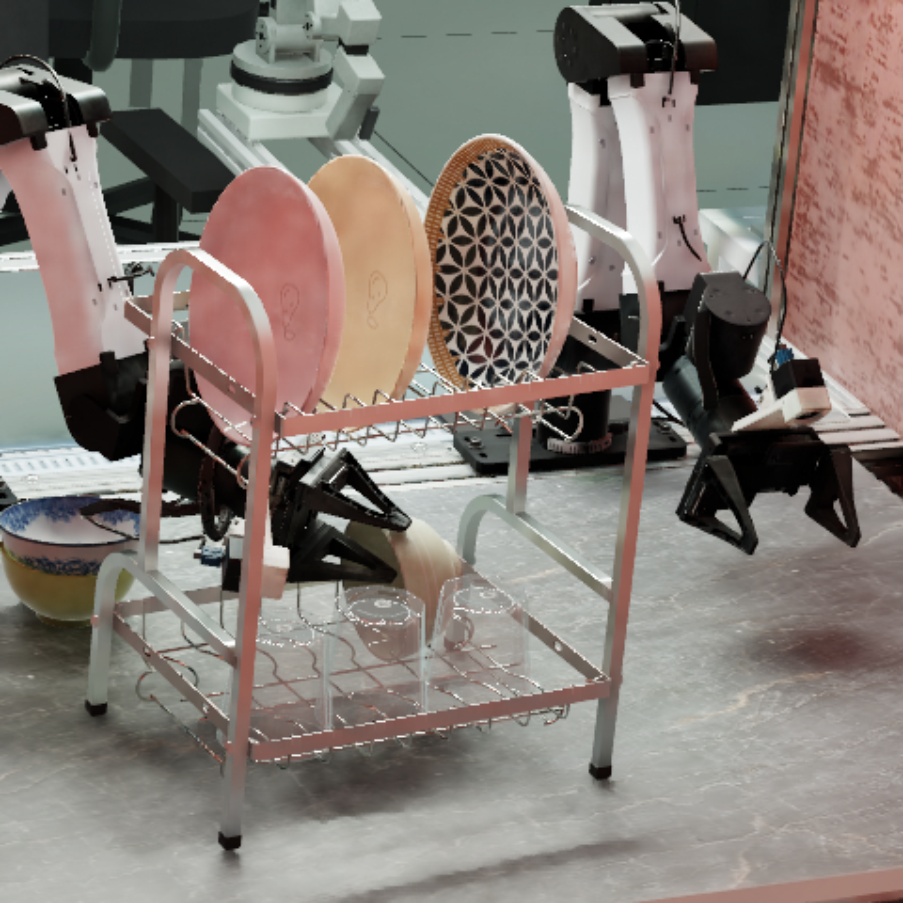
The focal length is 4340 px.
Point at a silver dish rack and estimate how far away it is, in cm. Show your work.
Position in the image: (597, 380)
Edge pixels: (141, 499), (635, 551)
Span in pixels = √((635 − 141)² + (551 − 499)²) = 497 px
Actual span ≈ 35.9 cm
Depth = focal length × actual span ÷ span in pixels = 4340 × 35.9 ÷ 497 = 313.5 cm
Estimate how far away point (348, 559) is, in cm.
327.6
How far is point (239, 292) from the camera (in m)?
2.934
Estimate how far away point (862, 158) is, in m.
3.914
